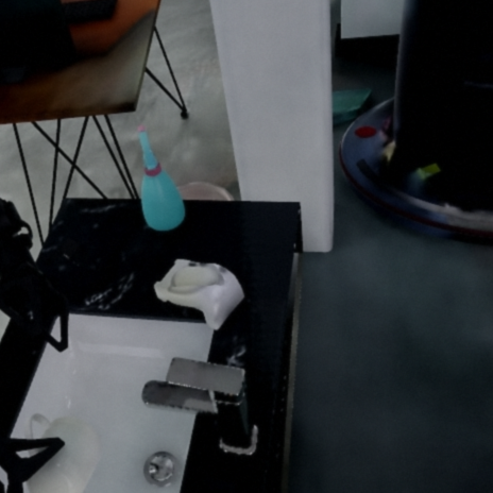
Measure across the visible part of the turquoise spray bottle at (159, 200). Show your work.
True size ≈ 7.6 cm
Edge pixels: (142, 205), (180, 195)
Apparent size = √((180 - 142)² + (205 - 195)²) = 39 px
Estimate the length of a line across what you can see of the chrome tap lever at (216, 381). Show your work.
True size ≈ 10.5 cm
Edge pixels: (166, 373), (245, 386)
Apparent size = √((245 - 166)² + (386 - 373)²) = 80 px
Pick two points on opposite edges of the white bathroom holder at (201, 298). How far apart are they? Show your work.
True size ≈ 13.4 cm
Edge pixels: (169, 271), (234, 307)
Apparent size = √((234 - 169)² + (307 - 271)²) = 74 px
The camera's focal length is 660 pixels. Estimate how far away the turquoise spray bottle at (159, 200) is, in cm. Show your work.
Distance = focal length · true size / apparent size = 660 · 7.6 / 39 = 128.6 cm
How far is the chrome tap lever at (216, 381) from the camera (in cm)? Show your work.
Distance = focal length · true size / apparent size = 660 · 10.5 / 80 = 86.6 cm
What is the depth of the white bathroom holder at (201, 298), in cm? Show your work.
Distance = focal length · true size / apparent size = 660 · 13.4 / 74 = 119.5 cm
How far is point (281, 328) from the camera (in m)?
1.092
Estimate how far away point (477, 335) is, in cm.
159.9
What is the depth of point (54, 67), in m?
2.070
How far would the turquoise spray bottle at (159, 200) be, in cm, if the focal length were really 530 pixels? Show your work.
Distance = focal length · true size / apparent size = 530 · 7.6 / 39 = 103.3 cm
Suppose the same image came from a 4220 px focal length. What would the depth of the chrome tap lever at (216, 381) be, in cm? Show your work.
Distance = focal length · true size / apparent size = 4220 · 10.5 / 80 = 553.9 cm
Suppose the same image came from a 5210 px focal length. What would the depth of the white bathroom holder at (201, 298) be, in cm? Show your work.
Distance = focal length · true size / apparent size = 5210 · 13.4 / 74 = 943.4 cm
